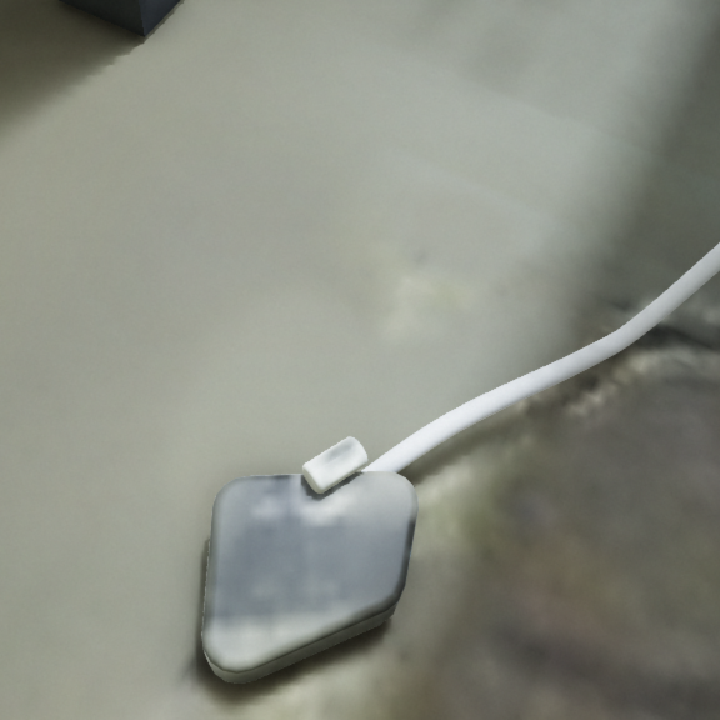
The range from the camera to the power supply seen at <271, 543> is 30.2 cm.
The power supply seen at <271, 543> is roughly 6.7 cm across.
